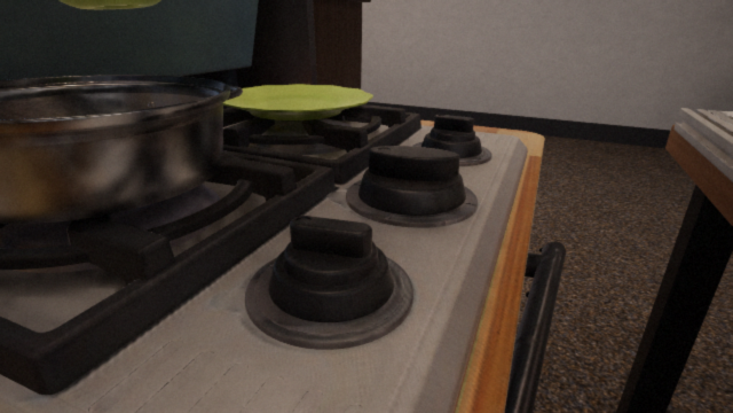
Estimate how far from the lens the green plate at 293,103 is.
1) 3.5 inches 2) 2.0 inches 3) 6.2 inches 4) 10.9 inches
4
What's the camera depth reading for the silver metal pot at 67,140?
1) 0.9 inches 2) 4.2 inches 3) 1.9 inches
2
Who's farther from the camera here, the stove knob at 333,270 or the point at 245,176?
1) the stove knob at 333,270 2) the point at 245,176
2
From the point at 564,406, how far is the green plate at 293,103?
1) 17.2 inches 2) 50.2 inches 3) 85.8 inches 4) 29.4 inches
4
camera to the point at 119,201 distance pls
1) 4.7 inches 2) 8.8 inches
1
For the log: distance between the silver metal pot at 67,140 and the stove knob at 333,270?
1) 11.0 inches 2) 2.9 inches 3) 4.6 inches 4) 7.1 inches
2
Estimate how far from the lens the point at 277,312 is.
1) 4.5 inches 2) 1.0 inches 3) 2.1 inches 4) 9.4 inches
1
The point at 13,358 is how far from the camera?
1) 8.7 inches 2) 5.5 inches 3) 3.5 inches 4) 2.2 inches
3
